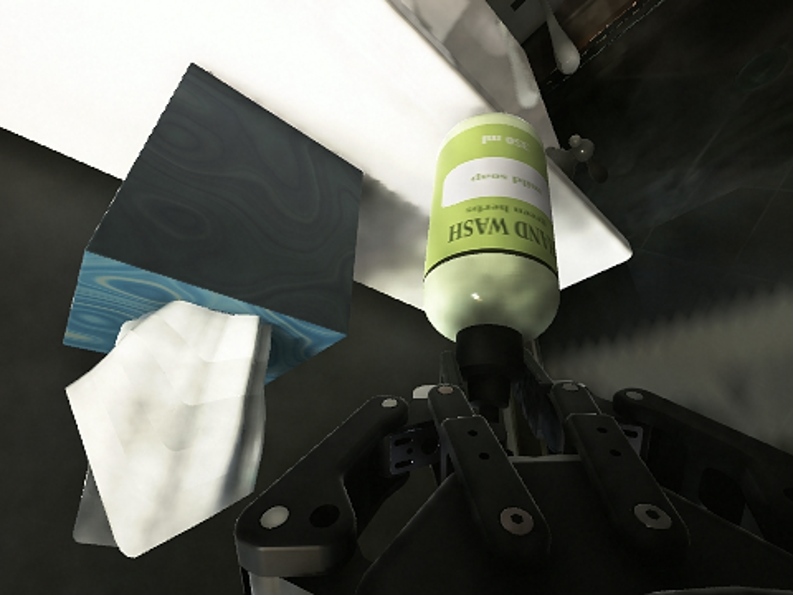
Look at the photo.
State whether the dark metallic handle at (579,144) appears left or right of the gripper. Reply in plain English.

Right, that's it.

Are the gripper fingertips closer than 10 centimeters to the blue tissue box at (215,192)?

No

How should the TCP move vertically in its camera image, up or down, to point straight at the dark metallic handle at (579,144)? Reply in plain English.

I'd say up.

tcp to the dark metallic handle at (579,144) along the approach axis, how far
Reply in plain English.

Approx. 22.3 centimeters.

